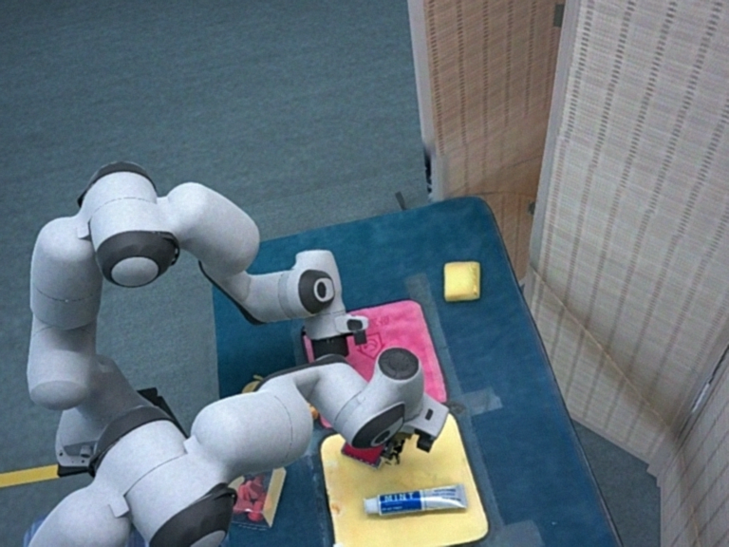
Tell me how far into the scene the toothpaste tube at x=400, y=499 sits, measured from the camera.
~1.41 metres
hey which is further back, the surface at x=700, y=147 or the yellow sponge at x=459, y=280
The yellow sponge at x=459, y=280
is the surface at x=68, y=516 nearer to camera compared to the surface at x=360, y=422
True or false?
True
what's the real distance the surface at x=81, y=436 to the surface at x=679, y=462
~1.48 metres
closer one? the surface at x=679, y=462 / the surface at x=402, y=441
The surface at x=402, y=441
